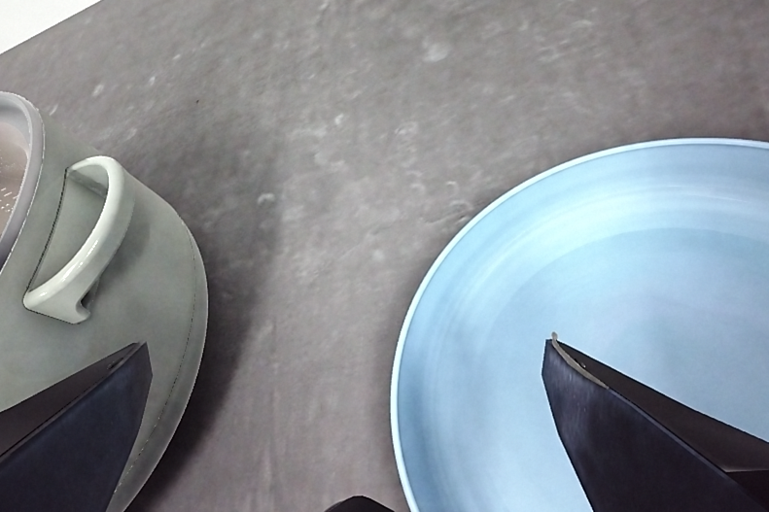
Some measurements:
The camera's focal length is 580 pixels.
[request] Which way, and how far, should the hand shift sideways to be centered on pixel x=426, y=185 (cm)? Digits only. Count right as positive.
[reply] 4.6
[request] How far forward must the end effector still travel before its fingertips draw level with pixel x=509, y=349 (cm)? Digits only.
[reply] 9.4
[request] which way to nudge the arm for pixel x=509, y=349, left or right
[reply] right
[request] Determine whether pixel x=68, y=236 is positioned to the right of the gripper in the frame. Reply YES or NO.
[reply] NO.
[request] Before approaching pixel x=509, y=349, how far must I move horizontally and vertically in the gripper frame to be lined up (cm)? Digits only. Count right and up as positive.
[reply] 7.0, -5.3
